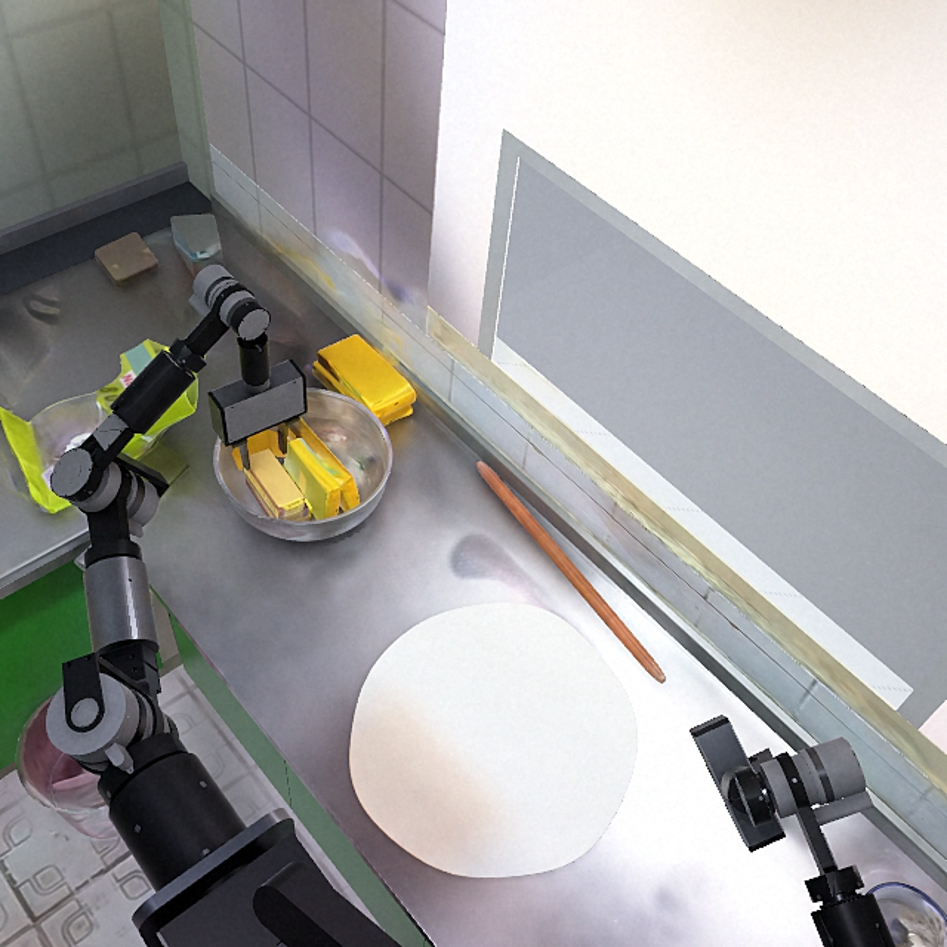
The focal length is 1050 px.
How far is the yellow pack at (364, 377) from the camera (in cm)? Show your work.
Physical size: about 9.1 cm
Edge pixels: (350, 393), (383, 358)
Apparent size = sqrt((383 - 350)^2 + (393 - 358)^2) = 48 px
Depth = focal length * physical size / apparent size = 1050 * 9.1 / 48 = 199.1 cm
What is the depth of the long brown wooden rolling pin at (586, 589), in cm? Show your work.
Physical size: about 50.3 cm
Edge pixels: (478, 461), (664, 681)
Apparent size = sqrt((664 - 478)^2 + (681 - 461)^2) = 288 px
Depth = focal length * physical size / apparent size = 1050 * 50.3 / 288 = 183.4 cm
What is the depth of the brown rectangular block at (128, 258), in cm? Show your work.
Physical size: about 10.2 cm
Edge pixels: (105, 270), (149, 248)
Apparent size = sqrt((149 - 105)^2 + (270 - 248)^2) = 49 px
Depth = focal length * physical size / apparent size = 1050 * 10.2 / 49 = 218.6 cm
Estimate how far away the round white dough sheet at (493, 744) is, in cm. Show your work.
Physical size: about 42.2 cm
Edge pixels: (392, 643), (593, 844)
Apparent size = sqrt((593 - 392)^2 + (844 - 643)^2) = 284 px
Depth = focal length * physical size / apparent size = 1050 * 42.2 / 284 = 156.0 cm
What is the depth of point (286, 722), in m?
1.547
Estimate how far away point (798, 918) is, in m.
1.429
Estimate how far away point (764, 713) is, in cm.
159.7
